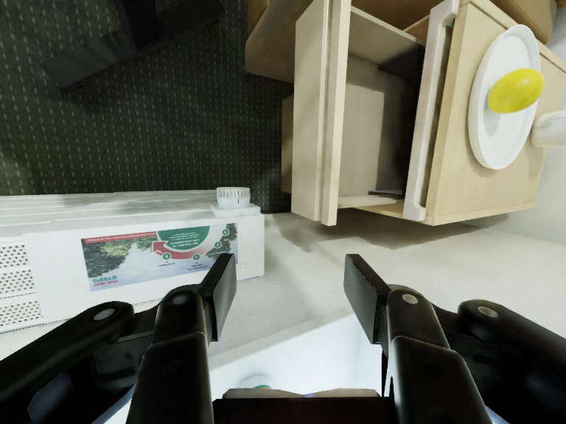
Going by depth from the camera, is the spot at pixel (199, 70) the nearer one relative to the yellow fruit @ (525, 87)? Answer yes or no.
No
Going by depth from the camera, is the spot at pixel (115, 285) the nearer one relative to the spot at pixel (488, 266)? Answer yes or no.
Yes
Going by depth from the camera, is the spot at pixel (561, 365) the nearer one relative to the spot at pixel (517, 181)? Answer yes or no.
Yes
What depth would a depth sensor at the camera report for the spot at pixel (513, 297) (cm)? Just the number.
35.6
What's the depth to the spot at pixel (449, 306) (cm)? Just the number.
32.7
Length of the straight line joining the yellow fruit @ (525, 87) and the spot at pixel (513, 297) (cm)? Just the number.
35.3
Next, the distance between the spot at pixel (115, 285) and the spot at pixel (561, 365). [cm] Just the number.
39.2
